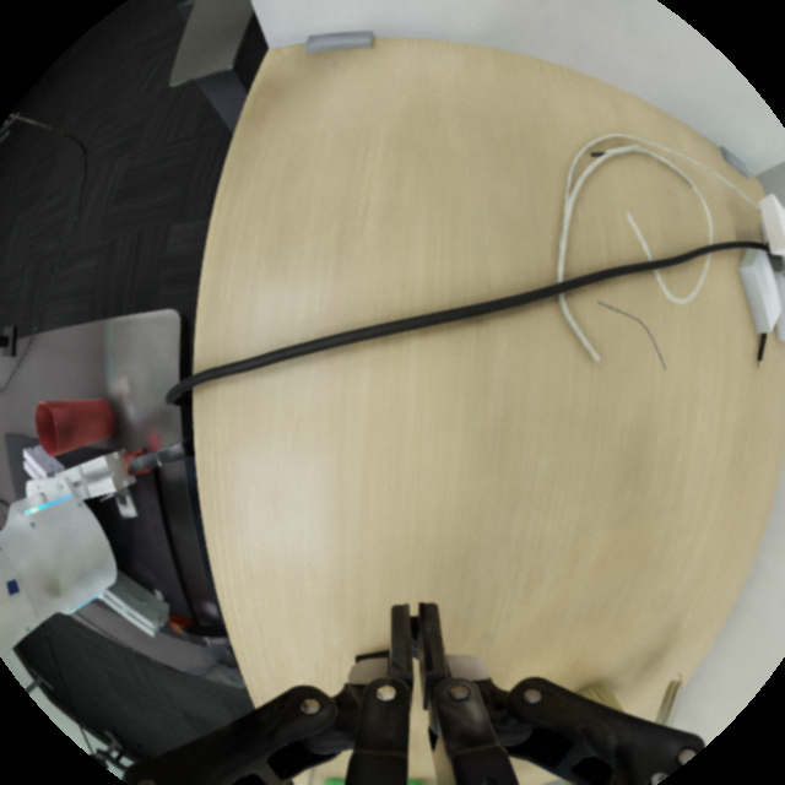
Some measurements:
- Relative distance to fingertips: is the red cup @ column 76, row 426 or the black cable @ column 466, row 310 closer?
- The black cable.
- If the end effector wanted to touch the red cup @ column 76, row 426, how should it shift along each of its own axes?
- Left: 35.3 centimeters / up: 4.0 centimeters / forward: 13.7 centimeters.
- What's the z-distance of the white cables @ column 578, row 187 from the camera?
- 19.8 centimeters.
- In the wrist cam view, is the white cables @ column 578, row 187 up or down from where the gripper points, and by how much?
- Up: 24.5 centimeters.
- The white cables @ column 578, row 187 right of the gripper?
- Yep.
